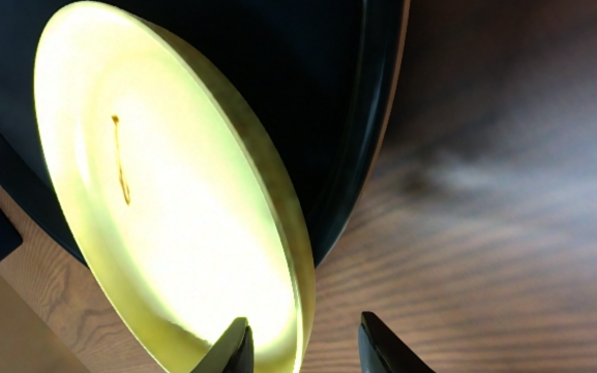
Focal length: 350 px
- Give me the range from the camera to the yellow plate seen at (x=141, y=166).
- 169 millimetres
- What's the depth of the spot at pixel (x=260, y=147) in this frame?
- 97 millimetres
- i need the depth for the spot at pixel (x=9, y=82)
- 221 millimetres
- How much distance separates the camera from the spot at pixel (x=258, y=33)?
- 112 millimetres
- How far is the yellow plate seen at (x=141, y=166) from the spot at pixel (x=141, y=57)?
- 54 millimetres
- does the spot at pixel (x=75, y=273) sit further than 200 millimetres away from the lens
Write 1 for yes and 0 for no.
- 1
